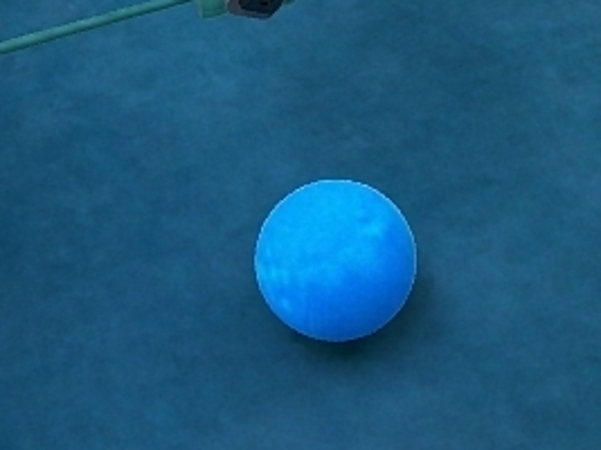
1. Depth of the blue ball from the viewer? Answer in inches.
22
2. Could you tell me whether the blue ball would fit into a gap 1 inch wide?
no
